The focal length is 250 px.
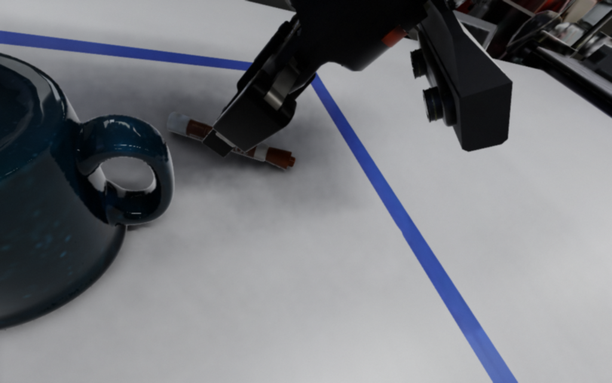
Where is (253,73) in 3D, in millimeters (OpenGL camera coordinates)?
(-34, 76, -163)

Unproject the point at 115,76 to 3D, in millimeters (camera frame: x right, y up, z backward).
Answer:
(-196, 118, -260)

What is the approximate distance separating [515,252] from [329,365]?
26.4 cm

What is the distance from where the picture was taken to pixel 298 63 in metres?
0.142

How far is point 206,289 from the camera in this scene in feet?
0.548

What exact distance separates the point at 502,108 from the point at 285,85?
10.9cm

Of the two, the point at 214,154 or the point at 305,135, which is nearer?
the point at 214,154

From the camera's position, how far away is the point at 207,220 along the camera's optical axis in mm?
197

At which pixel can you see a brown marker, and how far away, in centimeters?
(191, 125), 22.9 centimeters

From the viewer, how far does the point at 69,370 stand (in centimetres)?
12.6

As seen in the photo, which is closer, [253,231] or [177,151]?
[253,231]

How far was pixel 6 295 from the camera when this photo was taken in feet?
0.367

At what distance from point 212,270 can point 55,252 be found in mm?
82

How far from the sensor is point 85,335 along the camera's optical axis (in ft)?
0.445

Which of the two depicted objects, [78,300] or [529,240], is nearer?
[78,300]

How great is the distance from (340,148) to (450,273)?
17.4 centimetres

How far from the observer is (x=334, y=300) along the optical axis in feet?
0.624

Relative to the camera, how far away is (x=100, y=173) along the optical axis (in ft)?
0.462
